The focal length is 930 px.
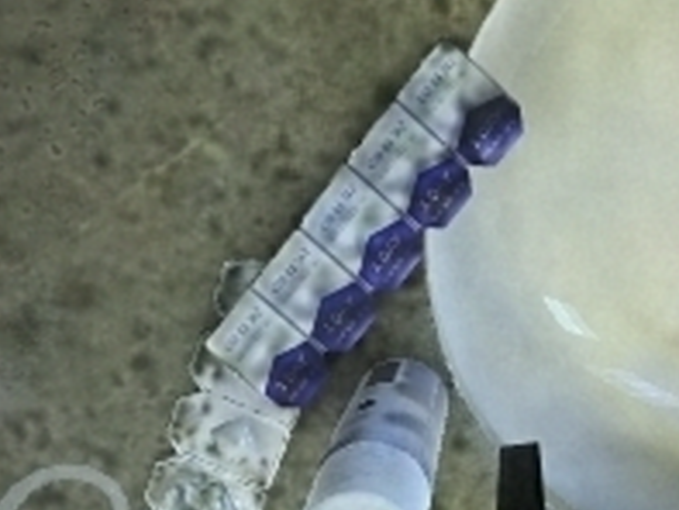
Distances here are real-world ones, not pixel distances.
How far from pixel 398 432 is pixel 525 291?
0.612 ft

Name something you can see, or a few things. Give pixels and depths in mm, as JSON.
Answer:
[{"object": "small bottle", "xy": [387, 401], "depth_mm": 315}]

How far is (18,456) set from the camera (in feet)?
1.313

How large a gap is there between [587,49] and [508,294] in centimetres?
12.3

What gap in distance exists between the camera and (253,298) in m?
0.356

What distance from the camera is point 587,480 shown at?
0.418 meters

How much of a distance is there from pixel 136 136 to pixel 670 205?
0.882 ft

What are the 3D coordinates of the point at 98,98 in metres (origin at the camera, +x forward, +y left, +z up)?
(0.367, 0.086, 0.057)

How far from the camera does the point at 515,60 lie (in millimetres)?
411

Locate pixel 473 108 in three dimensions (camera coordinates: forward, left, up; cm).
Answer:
(33.6, -4.9, 5.3)

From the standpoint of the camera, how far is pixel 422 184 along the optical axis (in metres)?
0.342

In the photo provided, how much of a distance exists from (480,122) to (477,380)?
0.129 metres

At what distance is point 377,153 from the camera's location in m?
0.343

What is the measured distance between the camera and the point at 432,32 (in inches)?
13.41

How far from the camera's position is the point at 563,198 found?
45.9 cm
